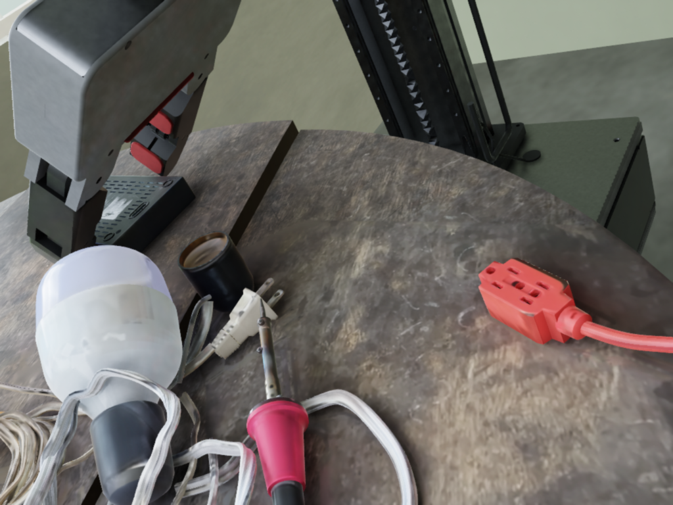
### Which one's further back, the white plug at pixel (239, 316) or the red extension socket at pixel (550, 302)?
The white plug sits farther back.

### Determine the additional camera distance of point (2, 361) over point (658, 317). I need it in cm.
About 20.6 centimetres.

### How much distance separates the camera from point (353, 409)? I need it in cm.
35.6 centimetres, roughly.

### How far is point (622, 391) from me, looking through this camera? I need it in cm.
Maybe 31.1 centimetres.

